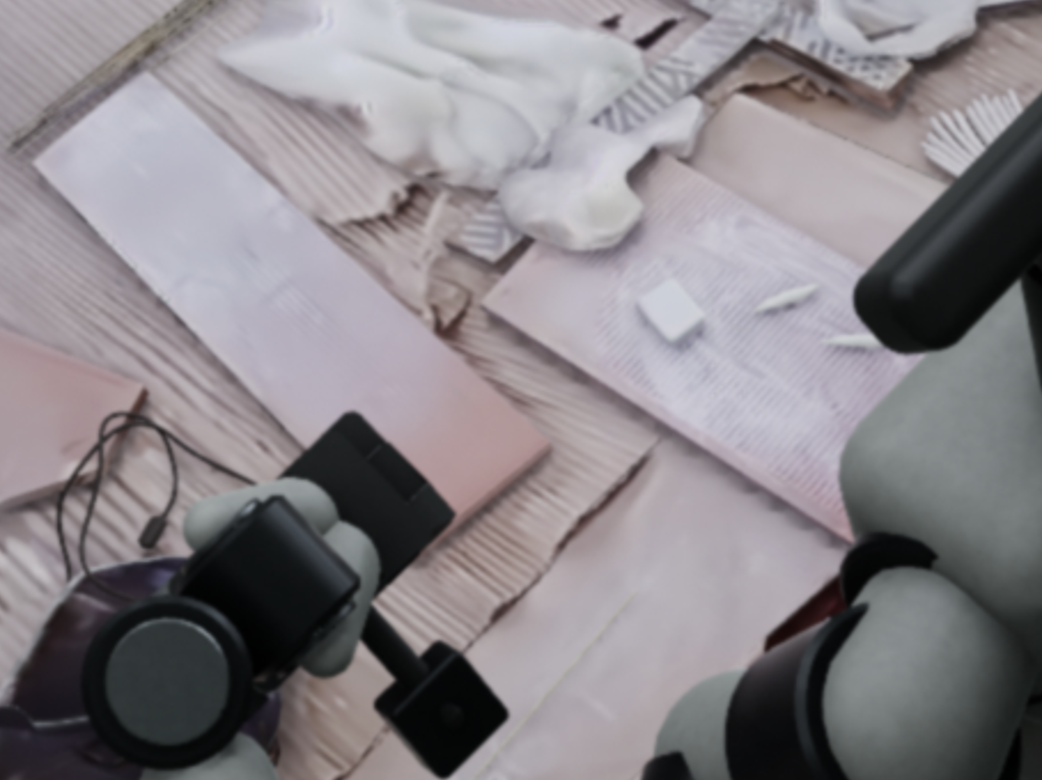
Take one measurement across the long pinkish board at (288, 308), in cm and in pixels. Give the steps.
True size ≈ 11.2 cm
Edge pixels: (226, 369), (345, 254)
Size in pixels = √((345 - 226)² + (369 - 254)²) = 165 px
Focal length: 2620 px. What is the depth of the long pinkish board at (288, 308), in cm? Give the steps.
Depth = focal length · true size / size in pixels = 2620 · 11.2 / 165 = 177.8 cm
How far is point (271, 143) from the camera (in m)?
1.841
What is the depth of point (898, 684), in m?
0.959
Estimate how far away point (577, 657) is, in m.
1.542
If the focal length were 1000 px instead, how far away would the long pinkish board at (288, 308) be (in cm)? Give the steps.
Depth = focal length · true size / size in pixels = 1000 · 11.2 / 165 = 67.9 cm
